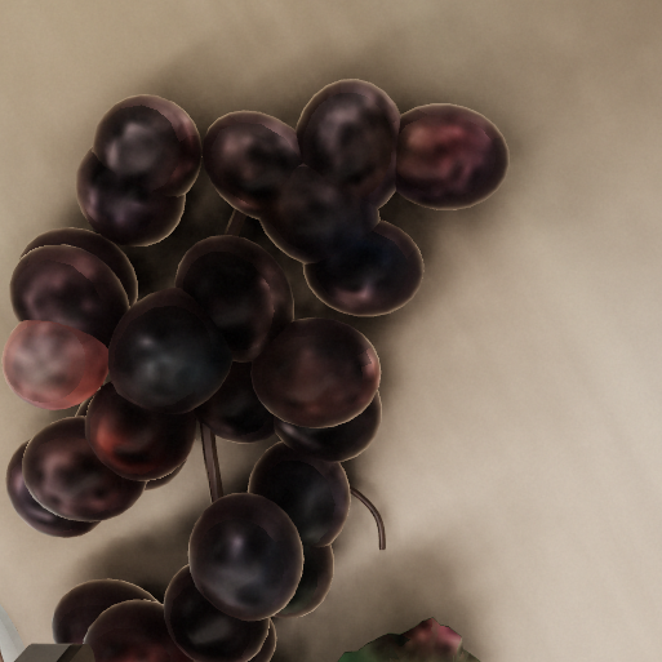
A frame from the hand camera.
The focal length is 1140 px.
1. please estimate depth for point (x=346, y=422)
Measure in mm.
207 mm
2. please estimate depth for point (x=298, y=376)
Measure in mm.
193 mm
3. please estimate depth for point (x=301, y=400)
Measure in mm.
194 mm
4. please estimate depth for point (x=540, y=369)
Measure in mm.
222 mm
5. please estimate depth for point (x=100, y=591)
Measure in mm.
220 mm
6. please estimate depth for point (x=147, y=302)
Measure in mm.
194 mm
